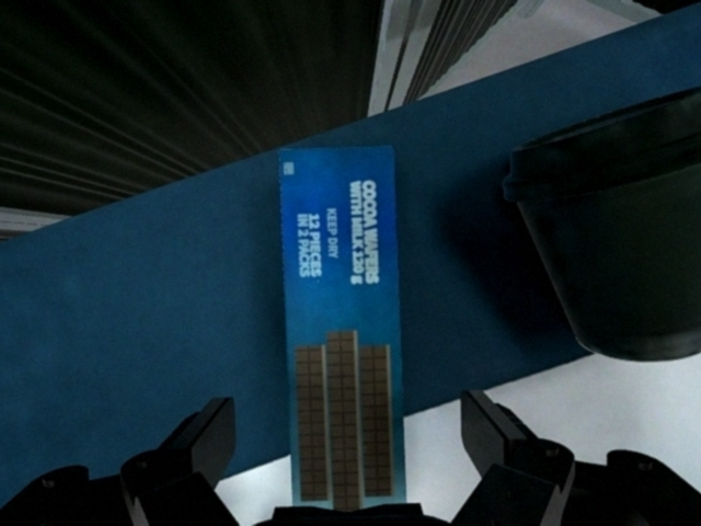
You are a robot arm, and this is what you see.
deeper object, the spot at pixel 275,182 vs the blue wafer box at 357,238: spot at pixel 275,182
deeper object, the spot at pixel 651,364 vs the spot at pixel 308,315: spot at pixel 651,364
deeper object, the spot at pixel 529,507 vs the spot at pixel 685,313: spot at pixel 685,313
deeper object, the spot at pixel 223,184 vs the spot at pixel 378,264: spot at pixel 223,184
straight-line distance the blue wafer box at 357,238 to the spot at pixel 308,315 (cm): 4
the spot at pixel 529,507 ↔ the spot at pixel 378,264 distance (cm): 11
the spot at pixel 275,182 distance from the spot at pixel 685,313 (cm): 20
